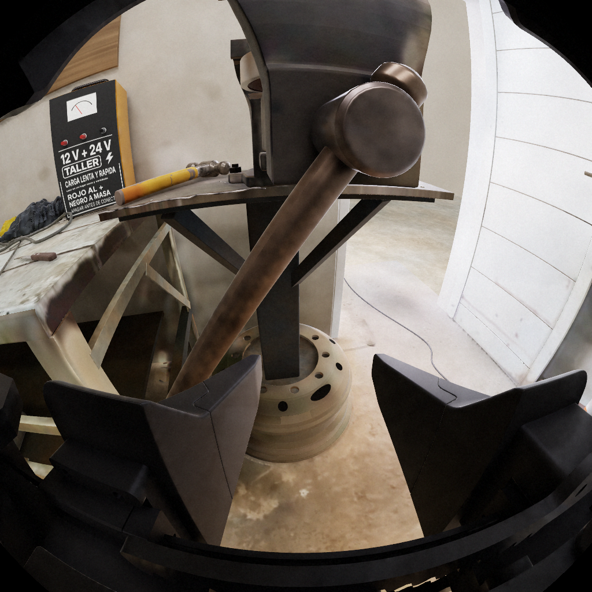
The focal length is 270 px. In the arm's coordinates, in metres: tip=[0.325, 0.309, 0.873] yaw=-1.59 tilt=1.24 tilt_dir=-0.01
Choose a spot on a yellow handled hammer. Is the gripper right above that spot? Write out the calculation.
Yellow handled hammer: pixel (139, 188)
Spot straight below the gripper: (302, 541)
Error right in the picture ≈ -0.228 m
Error up in the picture ≈ 0.257 m
Picture right, in the arm's axes = (cos(yaw), sin(yaw)) = (cos(-1.59), sin(-1.59)) = (-0.019, -1.000)
Picture up, in the arm's axes = (-sin(yaw), cos(yaw)) = (1.000, -0.019)
Move = error right × picture right + error up × picture up = -0.228 × (-0.019, -1.000) + 0.257 × (1.000, -0.019) = (0.261, 0.223) m
Goal = tip + move = (0.325, 0.309) + (0.261, 0.223) = (0.586, 0.532) m
Length of the move = √(0.261² + 0.223²) = 0.343 m
Lined up (within 0.02 m)? 0.343 ≥ 0.02, so no
